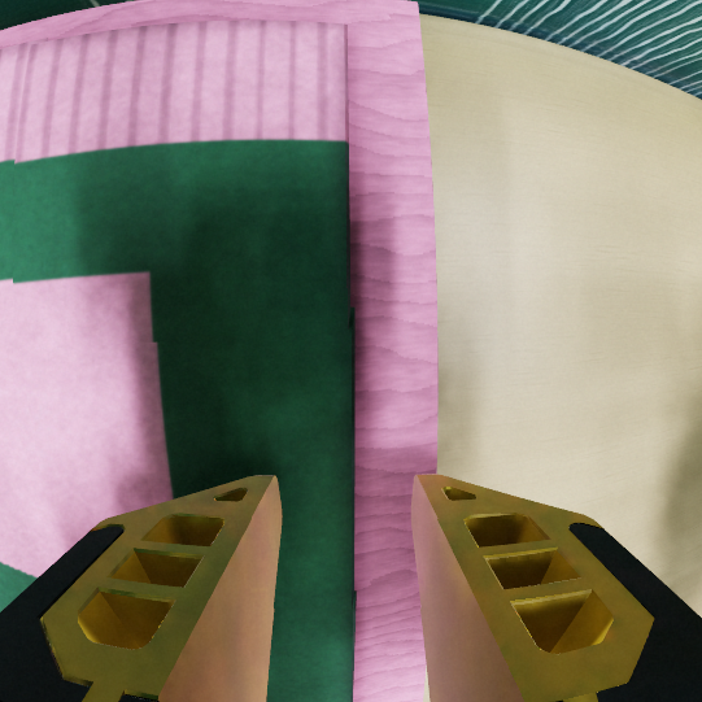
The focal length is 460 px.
what depth is the spot at [9, 181] at
[cm] Number only.

8.0

In three-dimensional space, how far apart are the spot at [107, 101] and the spot at [9, 181]? [cm] Number only.

2.8

For the spot at [509, 249] and the spot at [389, 280], which is farther from the camera?

spot at [509, 249]

From this vantage point, how far off is the spot at [256, 639]? [cm] Number only.

6.8

If you measured straight from the spot at [509, 249] to the spot at [345, 73] with a ruler, what would you get? [cm] Number only.

11.8

Please compute the straight-line distance between the spot at [389, 280] and the spot at [256, 639]. [cm] Number only.

8.0

The spot at [345, 73] and the spot at [511, 334]: which one is nearer to the camera?

spot at [345, 73]

How far away from the viewer does the spot at [107, 101] sit? [cm] Number only.

8.3

